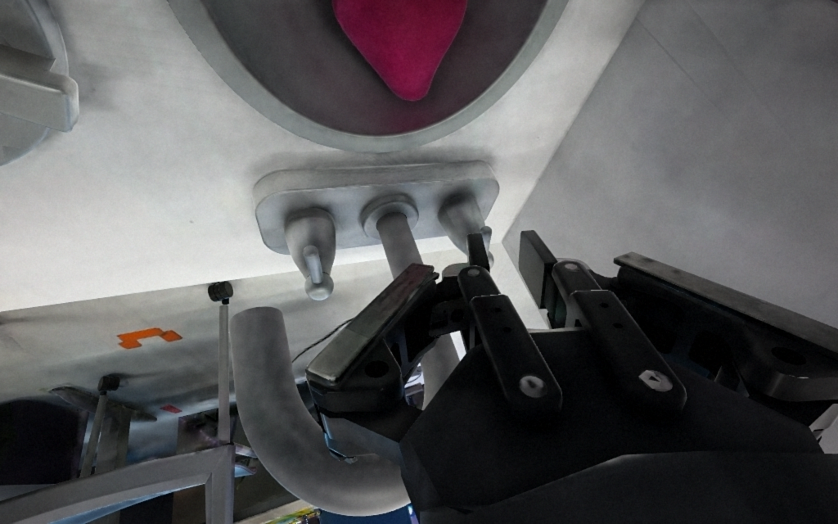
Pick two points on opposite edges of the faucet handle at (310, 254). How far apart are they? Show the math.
True span: about 2.4 cm
Edge pixels: (292, 258), (335, 249)
Span in pixels = sqrt((335 - 292)^2 + (258 - 249)^2) = 44 px
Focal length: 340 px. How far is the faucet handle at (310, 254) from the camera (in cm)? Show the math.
Depth = focal length * true span / span in pixels = 340 * 2.4 / 44 = 18.5 cm
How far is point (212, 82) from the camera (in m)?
0.143
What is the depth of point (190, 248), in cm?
21.4
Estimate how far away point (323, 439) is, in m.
0.113
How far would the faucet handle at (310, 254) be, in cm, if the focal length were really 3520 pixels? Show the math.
Depth = focal length * true span / span in pixels = 3520 * 2.4 / 44 = 192.0 cm
